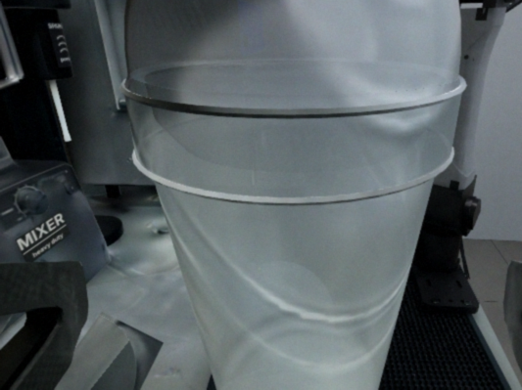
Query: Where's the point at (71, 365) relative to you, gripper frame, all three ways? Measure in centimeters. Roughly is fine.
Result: 13 centimeters left, 10 centimeters down and 11 centimeters forward
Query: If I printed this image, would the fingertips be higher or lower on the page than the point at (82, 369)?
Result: Higher
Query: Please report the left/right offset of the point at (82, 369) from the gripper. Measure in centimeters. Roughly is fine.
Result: 12 centimeters left
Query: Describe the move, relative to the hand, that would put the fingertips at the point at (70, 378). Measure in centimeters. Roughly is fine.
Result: 13 centimeters left, 11 centimeters down and 11 centimeters forward
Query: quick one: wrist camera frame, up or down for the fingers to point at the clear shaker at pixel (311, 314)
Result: Down
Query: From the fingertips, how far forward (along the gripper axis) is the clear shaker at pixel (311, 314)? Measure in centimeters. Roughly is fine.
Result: Approximately 1 centimeter
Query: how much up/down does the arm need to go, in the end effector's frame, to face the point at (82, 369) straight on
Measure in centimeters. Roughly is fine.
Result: 10 centimeters down
